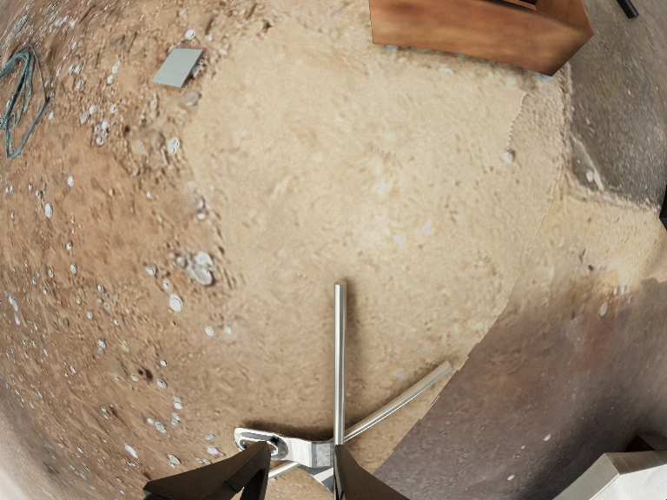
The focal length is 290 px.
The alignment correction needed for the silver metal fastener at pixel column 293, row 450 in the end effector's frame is 1.3 cm to the left and 4.3 cm down.
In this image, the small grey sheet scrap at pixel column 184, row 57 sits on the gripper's left.
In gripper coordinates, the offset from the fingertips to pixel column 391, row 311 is 5.2 cm to the right, 6.8 cm up and 4.8 cm forward.
